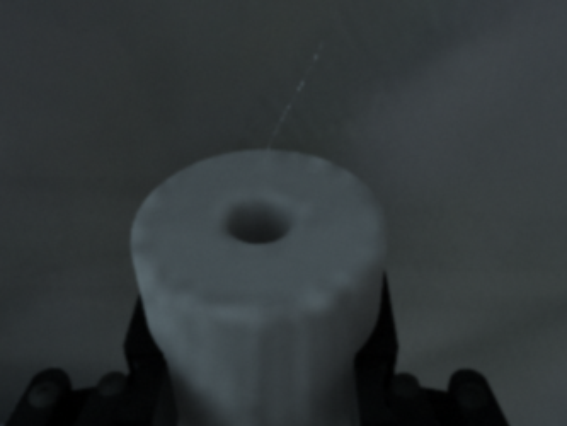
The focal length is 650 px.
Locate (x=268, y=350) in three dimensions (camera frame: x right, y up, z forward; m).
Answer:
(-0.002, -0.019, 0.091)

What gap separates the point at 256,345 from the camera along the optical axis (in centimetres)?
9.1

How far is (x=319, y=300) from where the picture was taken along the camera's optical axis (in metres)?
0.089

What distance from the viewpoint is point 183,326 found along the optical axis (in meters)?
0.093

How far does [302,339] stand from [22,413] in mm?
43

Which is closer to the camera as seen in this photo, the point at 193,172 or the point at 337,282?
the point at 337,282

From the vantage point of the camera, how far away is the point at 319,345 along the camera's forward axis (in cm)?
9.4

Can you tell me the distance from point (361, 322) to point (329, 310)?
1.1 centimetres

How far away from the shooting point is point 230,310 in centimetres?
8.8

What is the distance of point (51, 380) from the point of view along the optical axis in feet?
0.334

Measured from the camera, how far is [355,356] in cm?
10.3

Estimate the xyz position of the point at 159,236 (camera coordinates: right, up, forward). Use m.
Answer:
(-0.019, -0.004, 0.099)

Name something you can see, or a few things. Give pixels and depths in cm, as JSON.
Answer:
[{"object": "small white roll", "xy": [268, 348], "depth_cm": 9.1}]

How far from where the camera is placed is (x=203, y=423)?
0.108 metres

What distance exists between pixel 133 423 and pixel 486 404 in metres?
0.052

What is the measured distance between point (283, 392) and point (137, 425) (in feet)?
0.072
